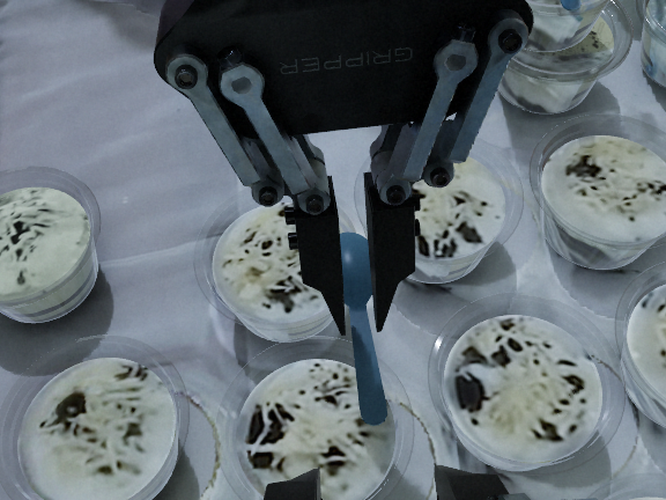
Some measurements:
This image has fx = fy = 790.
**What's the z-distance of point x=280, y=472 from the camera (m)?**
The camera is 0.310 metres from point x=280, y=472.

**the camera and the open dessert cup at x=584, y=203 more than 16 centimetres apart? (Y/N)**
Y.

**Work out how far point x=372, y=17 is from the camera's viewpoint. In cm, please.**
That's 18.8 centimetres.

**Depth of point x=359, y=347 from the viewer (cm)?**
I'd say 27.1 centimetres.

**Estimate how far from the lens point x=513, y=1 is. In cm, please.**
I'd say 18.9 centimetres.

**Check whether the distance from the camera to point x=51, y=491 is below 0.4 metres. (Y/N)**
Y.

